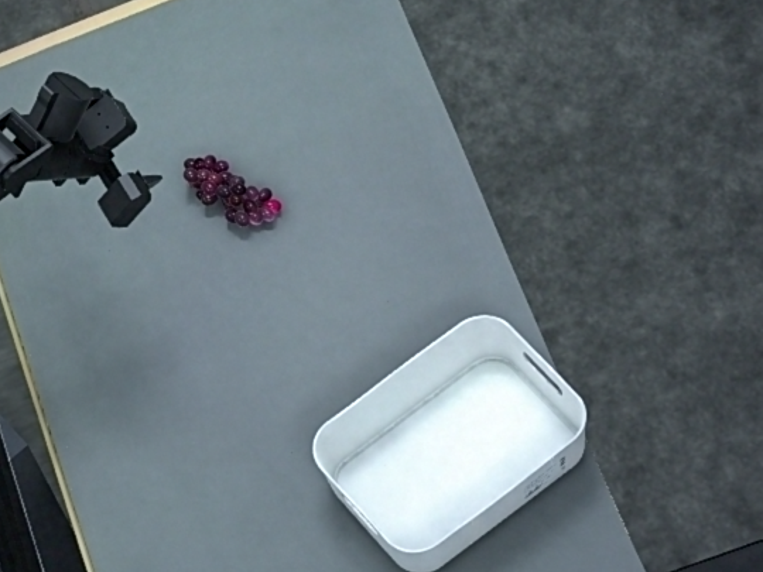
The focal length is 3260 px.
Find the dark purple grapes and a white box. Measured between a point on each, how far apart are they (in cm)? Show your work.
Dark purple grapes: pixel (221, 181), depth ≈ 414.2 cm
White box: pixel (462, 466), depth ≈ 390.3 cm
Offset in the image plane ≈ 44.1 cm
Depth offset = 414.2 - 390.3 = 23.9 cm
Straight-line distance = √(offset in the image plane² + depth offset²) = √(44.1² + 23.9²) = 50.2 cm
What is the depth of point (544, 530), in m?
3.841
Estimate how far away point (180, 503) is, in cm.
396.6
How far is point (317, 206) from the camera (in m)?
4.129
